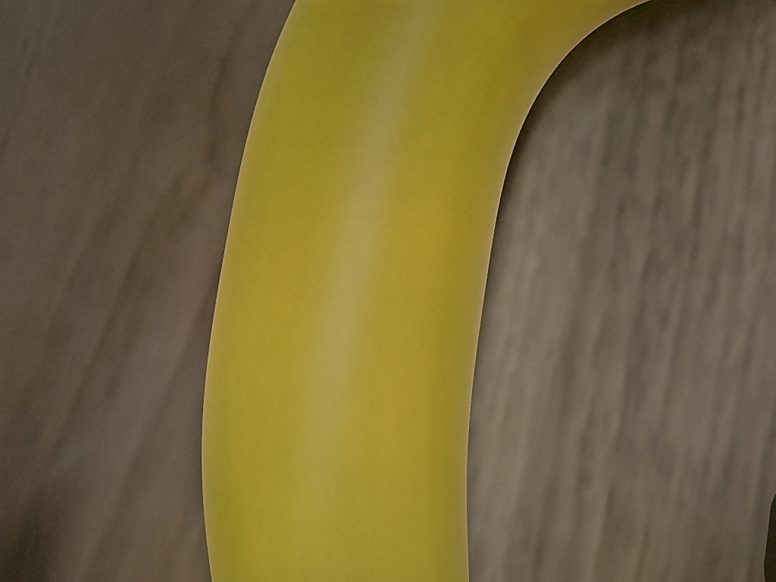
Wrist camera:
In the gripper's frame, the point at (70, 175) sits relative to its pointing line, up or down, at 1 inch up.
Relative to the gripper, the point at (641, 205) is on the right.
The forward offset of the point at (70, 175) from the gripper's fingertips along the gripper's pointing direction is 2 inches.
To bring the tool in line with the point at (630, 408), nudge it right.
